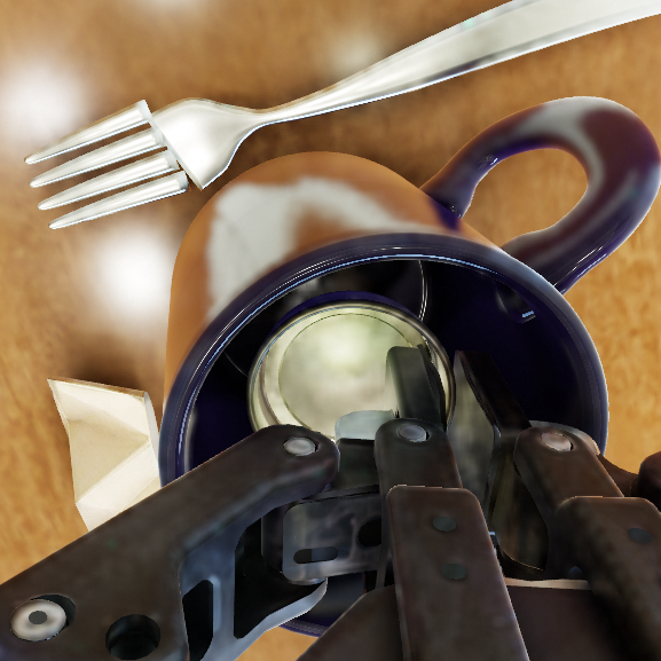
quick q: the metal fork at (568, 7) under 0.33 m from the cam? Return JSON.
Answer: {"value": true}
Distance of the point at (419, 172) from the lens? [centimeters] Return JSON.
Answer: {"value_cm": 22.3}
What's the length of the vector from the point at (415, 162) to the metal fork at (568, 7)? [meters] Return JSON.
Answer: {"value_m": 0.056}
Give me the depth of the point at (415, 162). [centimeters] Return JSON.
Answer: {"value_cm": 22.2}
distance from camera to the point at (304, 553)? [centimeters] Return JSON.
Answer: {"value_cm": 12.0}
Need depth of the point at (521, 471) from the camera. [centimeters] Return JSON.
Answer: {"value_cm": 12.5}
